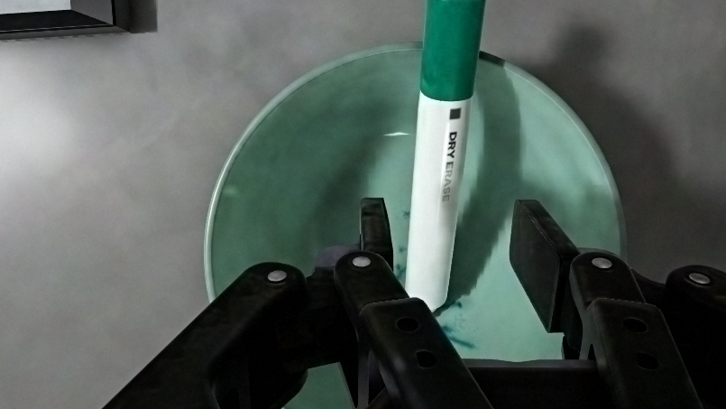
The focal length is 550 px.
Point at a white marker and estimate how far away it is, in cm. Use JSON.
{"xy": [448, 145], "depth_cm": 19.1}
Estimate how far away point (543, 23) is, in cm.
26.8
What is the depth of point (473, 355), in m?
0.238
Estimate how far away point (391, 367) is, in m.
0.084
